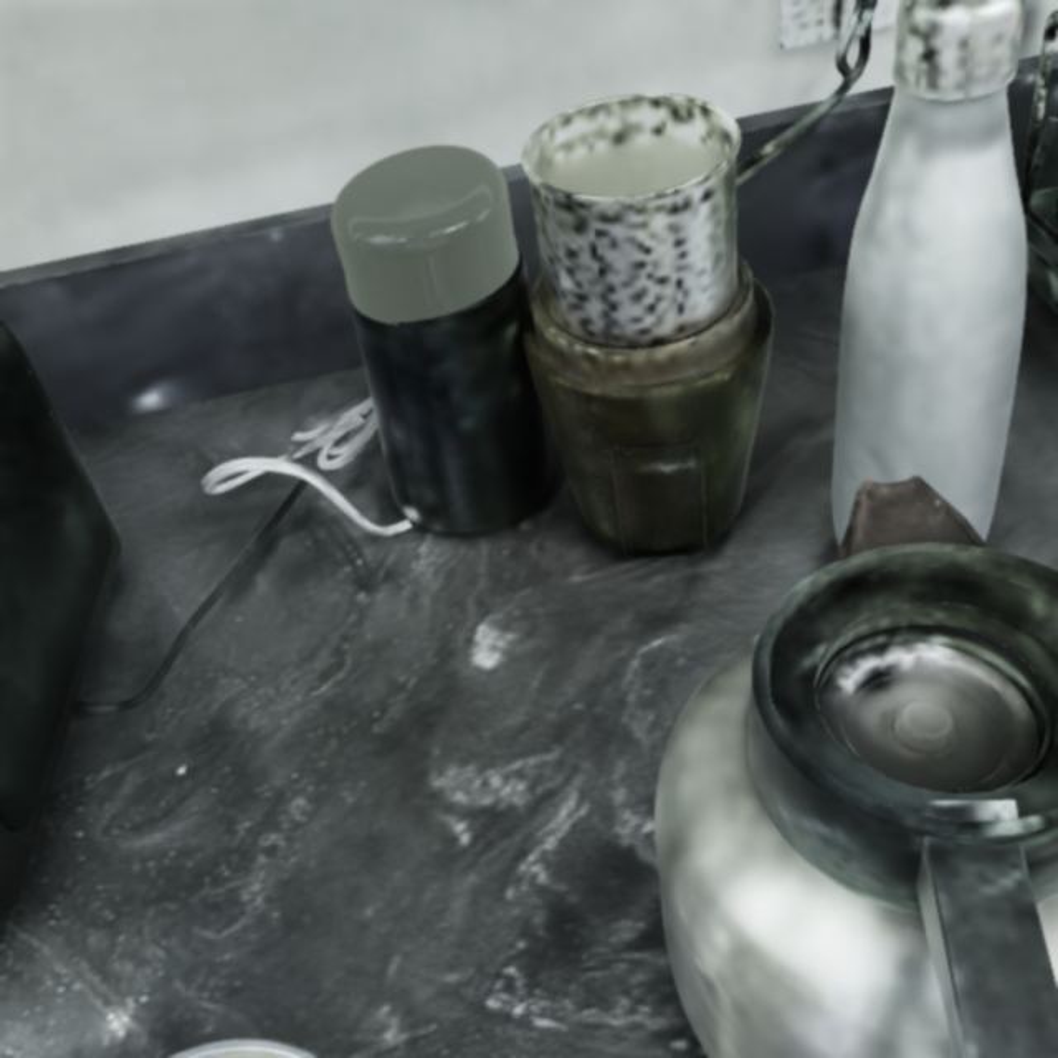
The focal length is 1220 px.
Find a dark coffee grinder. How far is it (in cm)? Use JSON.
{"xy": [473, 443], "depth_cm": 59.1}
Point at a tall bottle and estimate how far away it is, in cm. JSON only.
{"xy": [939, 219], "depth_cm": 43.7}
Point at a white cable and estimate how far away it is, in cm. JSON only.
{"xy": [356, 420], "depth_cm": 67.8}
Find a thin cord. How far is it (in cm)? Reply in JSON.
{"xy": [782, 141], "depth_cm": 65.2}
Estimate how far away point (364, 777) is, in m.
0.528
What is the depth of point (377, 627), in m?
0.592
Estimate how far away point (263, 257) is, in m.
0.693
